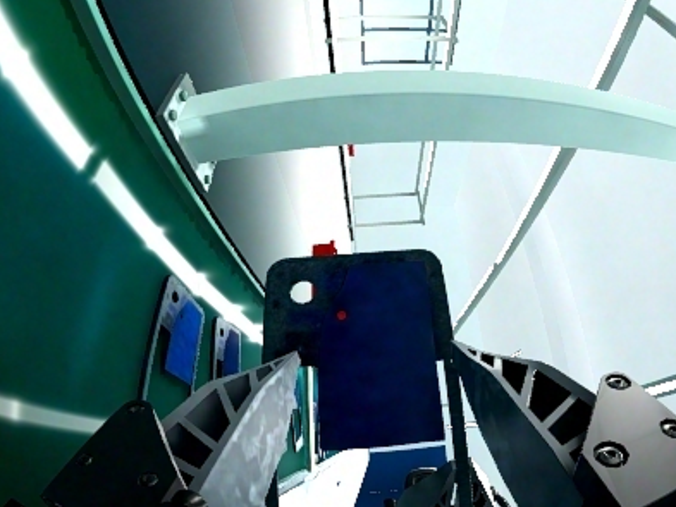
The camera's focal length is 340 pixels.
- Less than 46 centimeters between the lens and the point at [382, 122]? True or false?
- True
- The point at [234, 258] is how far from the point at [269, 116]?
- 20.9 centimeters
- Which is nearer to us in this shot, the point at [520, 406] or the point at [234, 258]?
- The point at [520, 406]
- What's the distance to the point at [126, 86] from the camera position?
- 19.8 centimeters
